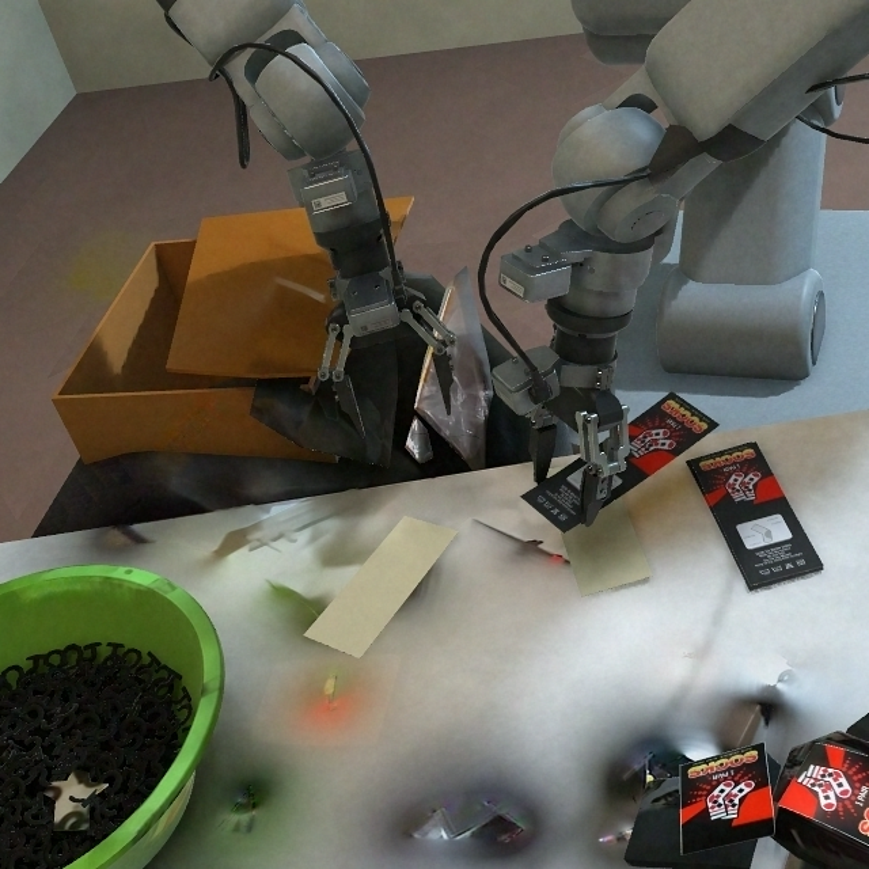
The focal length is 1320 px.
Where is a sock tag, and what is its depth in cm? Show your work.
Location: (785, 547)
Edges: (723, 529), (786, 498)
Apparent span = √((786 - 723)² + (529 - 498)²) = 70 px
True span ≈ 6.6 cm
Distance from the camera = focal length × true span / apparent span = 1320 × 6.6 / 70 = 124.5 cm
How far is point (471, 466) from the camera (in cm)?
136.6
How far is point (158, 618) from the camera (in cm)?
112.5
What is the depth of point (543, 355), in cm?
105.2
